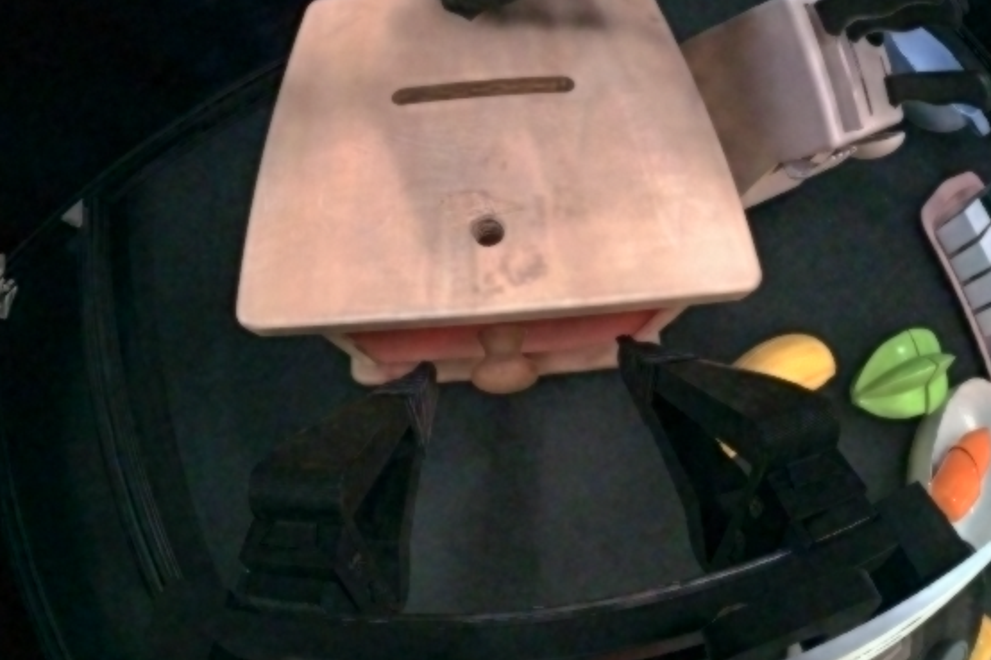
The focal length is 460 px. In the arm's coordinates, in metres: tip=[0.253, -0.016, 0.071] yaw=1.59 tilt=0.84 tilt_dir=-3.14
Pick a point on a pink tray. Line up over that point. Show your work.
Pink tray: pixel (959, 194)
Going straight down, the gripper lands at: (525, 361)
Error right in the picture ≈ 0.392 m
Error up in the picture ≈ 0.089 m
Picture right, in the arm's axes = (cos(yaw), sin(yaw)) = (cos(1.59), sin(1.59)) = (-0.019, 1.000)
Picture up, in the arm's axes = (-sin(yaw), cos(yaw)) = (-1.000, -0.019)
Move = error right × picture right + error up × picture up = 0.392 × (-0.019, 1.000) + 0.089 × (-1.000, -0.019) = (-0.096, 0.390) m
Target = tip + move = (0.253, -0.016) + (-0.096, 0.390) = (0.157, 0.374) m
Distance to move = √((-0.096)² + 0.390²) = 0.402 m
Lined up already (within 0.02 m)? 0.402 ≥ 0.02, so no
